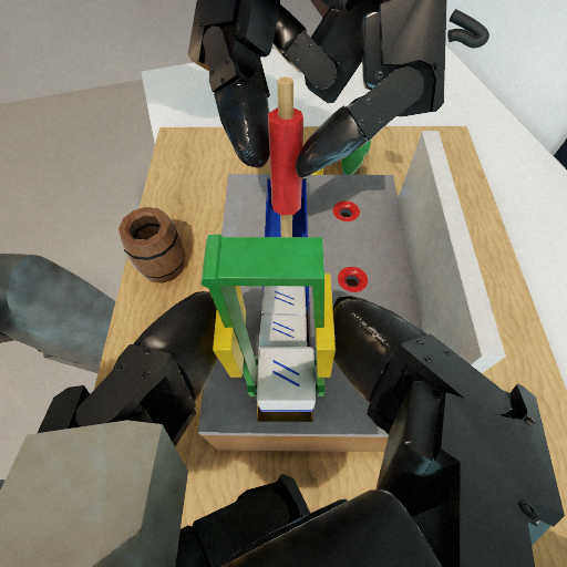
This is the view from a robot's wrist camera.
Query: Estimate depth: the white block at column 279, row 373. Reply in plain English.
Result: I'd say 6.8 in.
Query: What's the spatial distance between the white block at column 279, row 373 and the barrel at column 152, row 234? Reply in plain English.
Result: They're about 7.4 in apart.
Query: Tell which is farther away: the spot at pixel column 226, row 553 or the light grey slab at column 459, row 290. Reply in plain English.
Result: The light grey slab at column 459, row 290 is the more distant one.
